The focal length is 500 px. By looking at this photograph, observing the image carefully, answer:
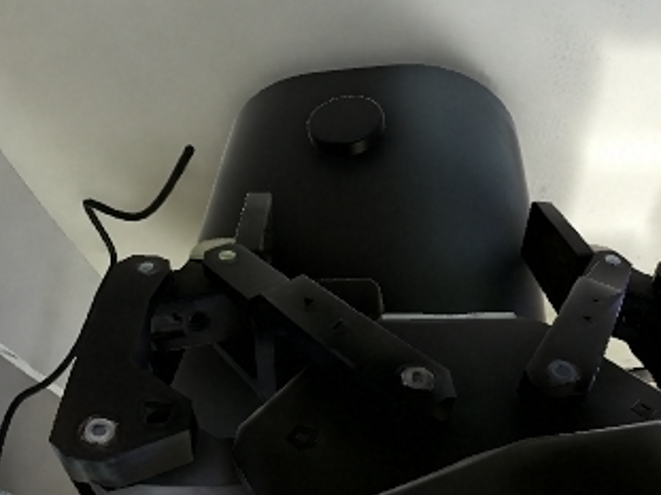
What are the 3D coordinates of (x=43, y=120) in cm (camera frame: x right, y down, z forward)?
(-18.0, -7.6, 27.0)

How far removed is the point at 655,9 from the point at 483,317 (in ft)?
0.59

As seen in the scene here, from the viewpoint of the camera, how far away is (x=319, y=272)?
0.16 metres

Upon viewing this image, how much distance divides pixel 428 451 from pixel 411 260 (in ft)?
0.28

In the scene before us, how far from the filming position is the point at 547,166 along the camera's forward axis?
0.26m

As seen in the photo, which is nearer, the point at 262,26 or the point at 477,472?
the point at 477,472

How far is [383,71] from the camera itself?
21.0 cm

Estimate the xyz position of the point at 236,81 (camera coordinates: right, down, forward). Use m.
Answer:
(-0.047, -0.082, 0.238)

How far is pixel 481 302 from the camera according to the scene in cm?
14.6

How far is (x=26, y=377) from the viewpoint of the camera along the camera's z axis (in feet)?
1.17

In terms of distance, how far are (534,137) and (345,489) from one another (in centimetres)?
22.8

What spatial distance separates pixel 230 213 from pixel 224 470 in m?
0.12

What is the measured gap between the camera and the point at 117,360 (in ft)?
0.27

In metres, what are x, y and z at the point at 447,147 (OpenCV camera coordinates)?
(0.044, -0.037, 0.180)

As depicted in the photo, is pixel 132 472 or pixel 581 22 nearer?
pixel 132 472

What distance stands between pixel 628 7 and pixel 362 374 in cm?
20.4

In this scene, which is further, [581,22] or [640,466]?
[581,22]

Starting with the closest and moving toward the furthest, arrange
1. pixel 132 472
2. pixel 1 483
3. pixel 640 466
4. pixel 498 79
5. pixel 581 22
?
pixel 640 466 < pixel 132 472 < pixel 581 22 < pixel 498 79 < pixel 1 483

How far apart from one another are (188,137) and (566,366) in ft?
0.80

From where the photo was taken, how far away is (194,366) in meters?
0.15

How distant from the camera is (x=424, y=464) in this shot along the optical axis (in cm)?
7.0

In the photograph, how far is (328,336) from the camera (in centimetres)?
8.6

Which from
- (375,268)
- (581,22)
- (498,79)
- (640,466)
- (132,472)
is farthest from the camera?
(498,79)
